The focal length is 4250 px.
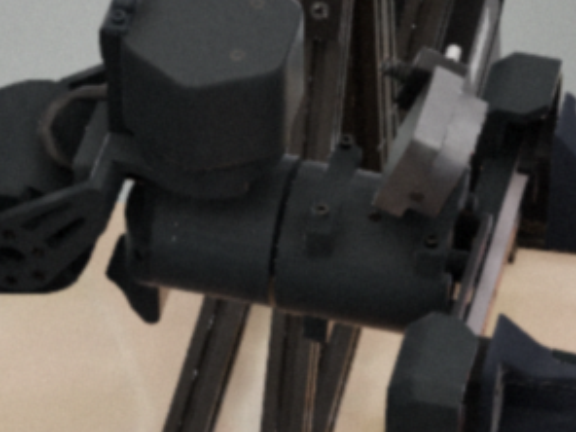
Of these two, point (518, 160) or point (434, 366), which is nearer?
point (434, 366)

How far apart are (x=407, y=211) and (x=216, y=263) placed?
0.07m

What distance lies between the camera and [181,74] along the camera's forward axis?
58.62 inches

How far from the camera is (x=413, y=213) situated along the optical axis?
1545mm

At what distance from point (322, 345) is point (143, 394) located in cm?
9.0

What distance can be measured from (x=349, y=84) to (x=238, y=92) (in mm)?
524

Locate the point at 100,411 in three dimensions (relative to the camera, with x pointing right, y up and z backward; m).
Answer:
(-0.090, -0.094, -2.034)

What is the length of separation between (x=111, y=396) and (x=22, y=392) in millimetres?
44

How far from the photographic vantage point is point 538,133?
1.60 m

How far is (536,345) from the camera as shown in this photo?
151.4cm

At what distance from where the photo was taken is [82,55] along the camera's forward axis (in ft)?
11.01

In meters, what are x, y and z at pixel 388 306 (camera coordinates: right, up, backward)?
(0.036, -0.033, -1.548)

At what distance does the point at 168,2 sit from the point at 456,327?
155 mm

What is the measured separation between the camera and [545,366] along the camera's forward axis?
1.51 metres

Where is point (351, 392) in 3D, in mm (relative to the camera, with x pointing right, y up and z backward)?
(30, -84, -2033)

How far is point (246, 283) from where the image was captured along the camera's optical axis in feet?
5.11

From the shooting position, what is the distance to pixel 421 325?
4.937ft

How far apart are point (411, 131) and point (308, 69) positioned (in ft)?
1.39

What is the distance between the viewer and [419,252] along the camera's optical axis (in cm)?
153.1
